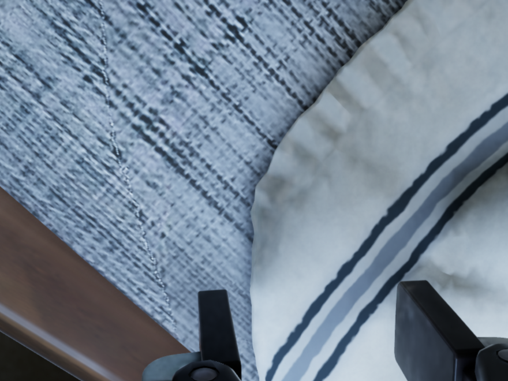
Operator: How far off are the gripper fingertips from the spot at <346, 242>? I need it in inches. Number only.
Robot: 1.0
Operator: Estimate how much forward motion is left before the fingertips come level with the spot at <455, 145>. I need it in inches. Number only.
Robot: 0.8
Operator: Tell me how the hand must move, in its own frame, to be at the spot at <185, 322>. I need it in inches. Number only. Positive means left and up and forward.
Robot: [1.2, -0.4, 0.8]
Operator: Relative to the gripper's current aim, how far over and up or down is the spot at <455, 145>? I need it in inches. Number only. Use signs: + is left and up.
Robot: [-1.6, 1.5]
